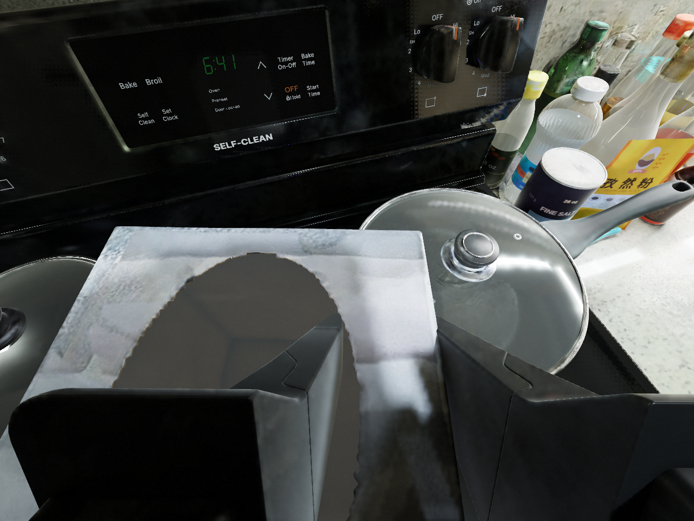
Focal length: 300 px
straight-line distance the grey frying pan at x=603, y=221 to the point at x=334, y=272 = 439 mm
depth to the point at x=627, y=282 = 482 mm
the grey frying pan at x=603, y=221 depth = 385 mm
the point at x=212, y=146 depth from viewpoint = 338 mm
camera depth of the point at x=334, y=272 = 99 mm
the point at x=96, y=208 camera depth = 386 mm
